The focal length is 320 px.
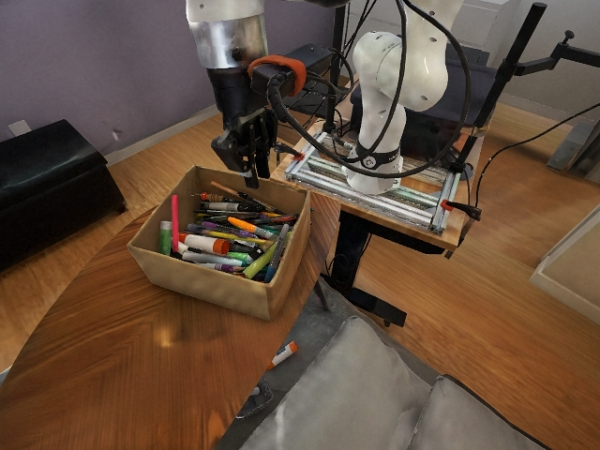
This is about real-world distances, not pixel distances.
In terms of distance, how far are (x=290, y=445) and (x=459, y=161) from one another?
3.079 feet

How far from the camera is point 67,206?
1640mm

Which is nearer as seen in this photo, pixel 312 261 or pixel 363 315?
pixel 312 261

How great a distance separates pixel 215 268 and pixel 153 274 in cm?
10.6

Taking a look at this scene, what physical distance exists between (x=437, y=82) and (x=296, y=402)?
2.432ft

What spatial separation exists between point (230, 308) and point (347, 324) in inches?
16.28

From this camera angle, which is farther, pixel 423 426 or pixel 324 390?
pixel 324 390

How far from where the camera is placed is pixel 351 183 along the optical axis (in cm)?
95.5

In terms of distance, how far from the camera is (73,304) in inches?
20.49

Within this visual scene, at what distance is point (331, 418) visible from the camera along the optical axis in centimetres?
68.1

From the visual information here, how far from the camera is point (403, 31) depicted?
1.008ft

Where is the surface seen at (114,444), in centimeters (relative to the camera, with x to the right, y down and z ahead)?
(-23.1, 27.5, 39.7)

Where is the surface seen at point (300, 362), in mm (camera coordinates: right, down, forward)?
(1, 391, 905)

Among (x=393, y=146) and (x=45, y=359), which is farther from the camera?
(x=393, y=146)

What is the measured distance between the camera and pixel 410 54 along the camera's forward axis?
63.6 cm

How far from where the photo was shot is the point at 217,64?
1.207ft

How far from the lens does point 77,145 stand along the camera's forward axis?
1.62 meters
